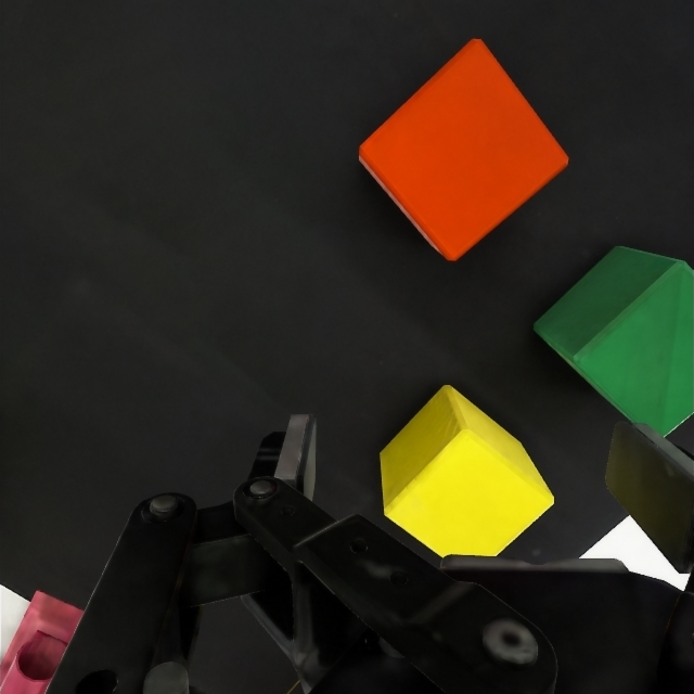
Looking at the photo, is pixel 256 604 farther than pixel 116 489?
No

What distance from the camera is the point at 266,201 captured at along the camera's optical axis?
22.5 centimetres

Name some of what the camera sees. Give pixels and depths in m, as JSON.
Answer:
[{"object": "red cube", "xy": [479, 139], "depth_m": 0.168}, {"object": "yellow cube", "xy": [458, 491], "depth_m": 0.207}]

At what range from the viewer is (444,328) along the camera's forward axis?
0.787ft

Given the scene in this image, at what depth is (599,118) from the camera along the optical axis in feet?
0.697

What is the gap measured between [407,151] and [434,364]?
0.106 m

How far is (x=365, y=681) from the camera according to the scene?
0.224 feet

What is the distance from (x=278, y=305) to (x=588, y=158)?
14.4 centimetres

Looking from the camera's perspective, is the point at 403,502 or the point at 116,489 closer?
the point at 403,502

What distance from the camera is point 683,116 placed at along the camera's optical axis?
211mm

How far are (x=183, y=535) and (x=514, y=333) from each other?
0.184 meters

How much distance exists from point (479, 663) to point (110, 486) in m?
0.251

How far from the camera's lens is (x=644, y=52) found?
20.5cm

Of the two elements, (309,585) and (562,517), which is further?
(562,517)

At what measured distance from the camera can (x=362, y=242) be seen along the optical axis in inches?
9.02

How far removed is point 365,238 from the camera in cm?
22.9

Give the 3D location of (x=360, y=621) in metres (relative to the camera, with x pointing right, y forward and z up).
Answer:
(0.002, 0.094, -0.049)

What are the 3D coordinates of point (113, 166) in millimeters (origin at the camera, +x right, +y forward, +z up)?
(-98, 222, 76)
